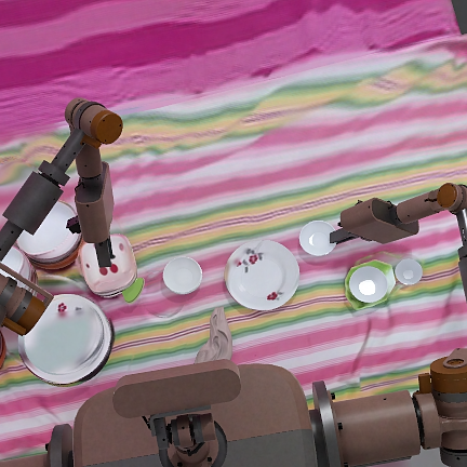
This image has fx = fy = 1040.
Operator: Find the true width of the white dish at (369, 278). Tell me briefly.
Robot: It's about 0.08 m across.
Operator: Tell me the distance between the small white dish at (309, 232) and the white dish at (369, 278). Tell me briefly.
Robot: Somewhere around 0.16 m.
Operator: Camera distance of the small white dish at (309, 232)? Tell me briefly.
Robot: The depth is 2.17 m.
